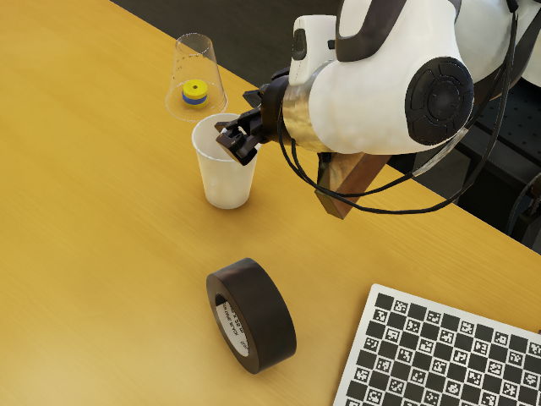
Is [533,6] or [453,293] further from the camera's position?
[453,293]

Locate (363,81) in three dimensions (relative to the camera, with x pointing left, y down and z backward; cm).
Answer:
(-7.7, -10.0, -64.6)

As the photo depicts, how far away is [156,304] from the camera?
95.2 cm

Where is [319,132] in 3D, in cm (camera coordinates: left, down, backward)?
(-4.4, -6.4, -71.2)

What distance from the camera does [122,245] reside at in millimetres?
1009

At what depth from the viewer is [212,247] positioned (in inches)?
39.86

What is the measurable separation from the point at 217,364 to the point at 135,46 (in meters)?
0.598

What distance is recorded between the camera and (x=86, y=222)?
1032 millimetres

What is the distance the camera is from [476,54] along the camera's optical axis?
0.685m

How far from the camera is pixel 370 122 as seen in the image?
0.641 metres

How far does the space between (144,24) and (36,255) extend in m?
0.495

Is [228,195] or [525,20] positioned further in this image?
[228,195]

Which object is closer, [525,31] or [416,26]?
[416,26]

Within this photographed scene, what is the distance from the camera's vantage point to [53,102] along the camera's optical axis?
3.873ft

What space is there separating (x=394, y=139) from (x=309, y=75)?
0.415ft

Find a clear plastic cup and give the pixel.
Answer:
[192,66]

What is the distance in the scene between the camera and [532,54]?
3.748 feet

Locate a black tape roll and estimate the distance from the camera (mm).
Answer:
(263,309), 820 mm

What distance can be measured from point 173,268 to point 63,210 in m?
0.179
